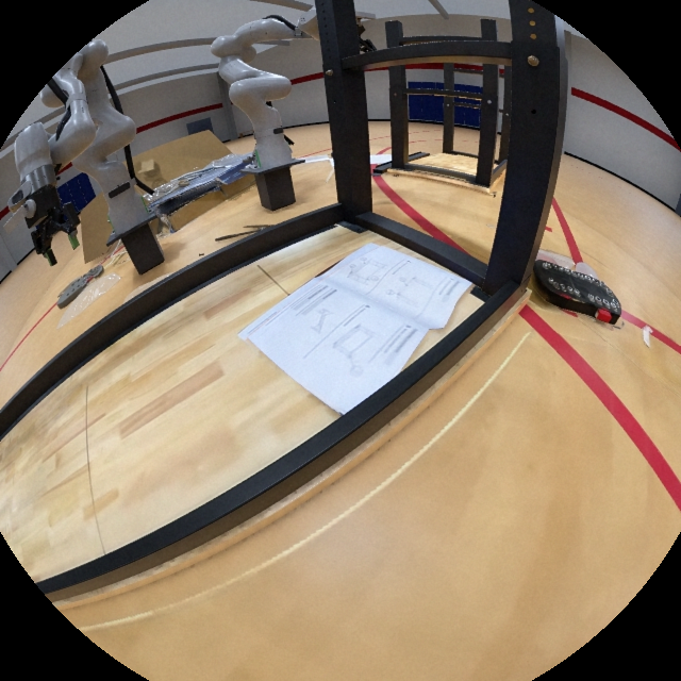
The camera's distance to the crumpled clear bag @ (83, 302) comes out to 736 mm.
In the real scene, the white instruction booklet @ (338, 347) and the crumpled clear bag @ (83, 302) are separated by 1106 mm, point to point.
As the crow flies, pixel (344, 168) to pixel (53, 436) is 1001 mm.
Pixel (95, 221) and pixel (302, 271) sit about 1540 mm from each other.
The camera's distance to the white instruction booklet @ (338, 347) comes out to 432 mm.
